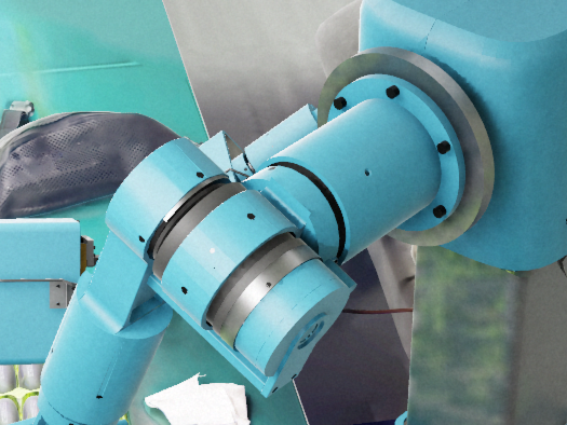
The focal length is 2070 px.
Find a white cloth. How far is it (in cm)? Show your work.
Pixel: (181, 410)
Endpoints: (162, 411), (246, 400)
Size in the image = sqrt((246 - 162)**2 + (411 - 400)**2) = 85 px
Real size ~ 9.1 cm
Depth = focal length * real size / size in the image = 2070 * 9.1 / 85 = 221.6 cm
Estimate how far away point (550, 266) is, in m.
1.914
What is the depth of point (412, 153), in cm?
167.0
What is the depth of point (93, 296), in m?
1.673
